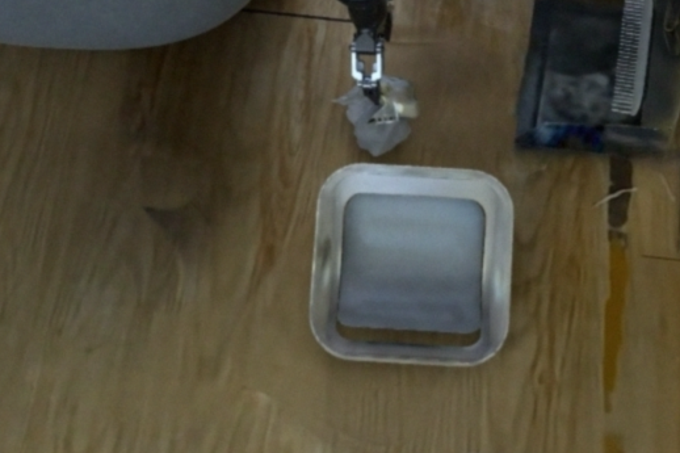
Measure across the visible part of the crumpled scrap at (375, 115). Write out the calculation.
Real size ≈ 9.4 cm
Edge pixels: (354, 128), (414, 94)
Size in pixels = √((414 - 354)² + (128 - 94)²) = 69 px
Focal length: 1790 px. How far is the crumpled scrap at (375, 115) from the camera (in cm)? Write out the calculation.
Distance from the camera = focal length · real size / size in pixels = 1790 · 9.4 / 69 = 243.9 cm
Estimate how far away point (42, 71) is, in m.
2.439
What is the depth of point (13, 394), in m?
2.188
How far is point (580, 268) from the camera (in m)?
2.302
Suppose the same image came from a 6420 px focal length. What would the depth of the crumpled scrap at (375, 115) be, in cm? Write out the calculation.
Distance from the camera = focal length · real size / size in pixels = 6420 · 9.4 / 69 = 874.6 cm
